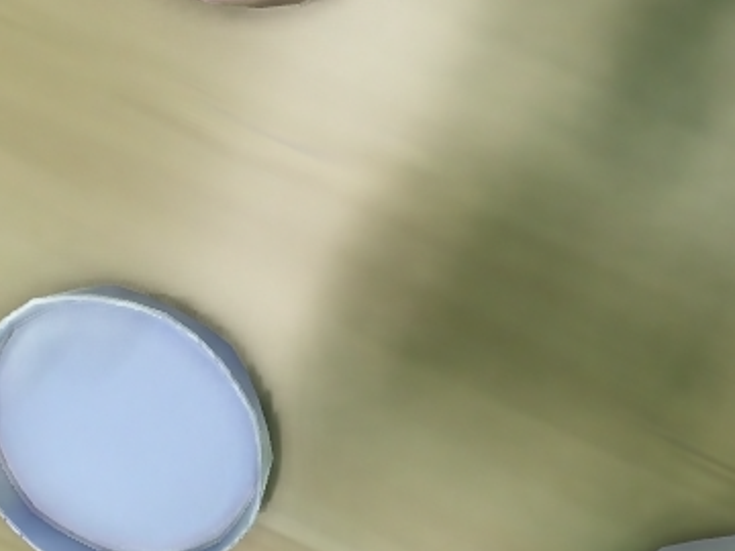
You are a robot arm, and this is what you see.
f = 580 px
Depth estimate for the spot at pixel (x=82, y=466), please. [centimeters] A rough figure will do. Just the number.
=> 20
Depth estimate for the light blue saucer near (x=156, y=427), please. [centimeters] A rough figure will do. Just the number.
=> 20
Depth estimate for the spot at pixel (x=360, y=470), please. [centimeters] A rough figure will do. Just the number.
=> 20
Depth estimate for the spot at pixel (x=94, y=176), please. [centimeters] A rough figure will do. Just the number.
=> 18
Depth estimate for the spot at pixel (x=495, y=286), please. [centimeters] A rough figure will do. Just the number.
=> 18
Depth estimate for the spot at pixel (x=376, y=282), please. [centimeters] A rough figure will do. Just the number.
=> 18
